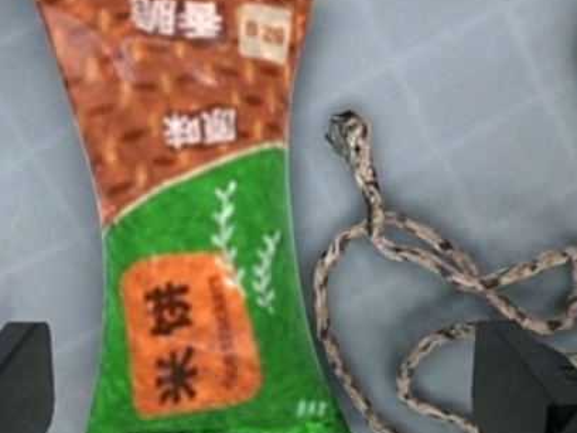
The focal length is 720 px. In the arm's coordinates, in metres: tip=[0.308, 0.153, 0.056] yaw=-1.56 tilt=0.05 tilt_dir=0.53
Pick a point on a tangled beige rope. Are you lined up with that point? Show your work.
Tangled beige rope: pixel (348, 136)
Where the gripper would land: (273, 232)
Offset right in the image ≈ 0.028 m
Offset up in the image ≈ 0.032 m
Image right, in the arm's axes = (cos(yaw), sin(yaw)) = (cos(-1.56), sin(-1.56)) = (0.011, -1.000)
Image up, in the arm's axes = (-sin(yaw), cos(yaw)) = (1.000, 0.011)
Move = offset right × image right + offset up × image up = 0.028 × (0.011, -1.000) + 0.032 × (1.000, 0.011) = (0.032, -0.028) m
Goal = tip + move = (0.308, 0.153) + (0.032, -0.028) = (0.340, 0.125) m
Distance to move = √(0.032² + (-0.028)²) = 0.043 m
Lined up (within 0.02 m)? 0.043 ≥ 0.02, so no
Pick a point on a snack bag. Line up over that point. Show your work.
Snack bag: pixel (200, 33)
Where the gripper would land: (273, 232)
Offset right in the image ≈ -0.025 m
Offset up in the image ≈ 0.069 m
Image right, in the arm's axes = (cos(yaw), sin(yaw)) = (cos(-1.56), sin(-1.56)) = (0.011, -1.000)
Image up, in the arm's axes = (-sin(yaw), cos(yaw)) = (1.000, 0.011)
Move = offset right × image right + offset up × image up = -0.025 × (0.011, -1.000) + 0.069 × (1.000, 0.011) = (0.069, 0.026) m
Goal = tip + move = (0.308, 0.153) + (0.069, 0.026) = (0.377, 0.179) m
Distance to move = √(0.069² + 0.026²) = 0.074 m
Lined up already (within 0.02 m)? 0.074 ≥ 0.02, so no
